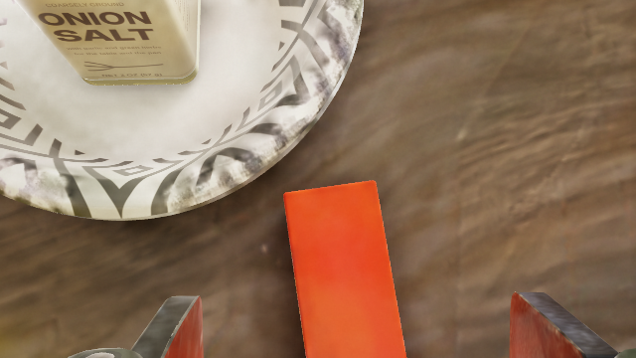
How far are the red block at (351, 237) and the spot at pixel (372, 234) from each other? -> 0.6 centimeters
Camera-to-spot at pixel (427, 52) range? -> 25.5 centimeters
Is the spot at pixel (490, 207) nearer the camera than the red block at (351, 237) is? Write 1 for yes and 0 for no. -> 0
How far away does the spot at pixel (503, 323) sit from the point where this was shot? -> 23.2 centimeters
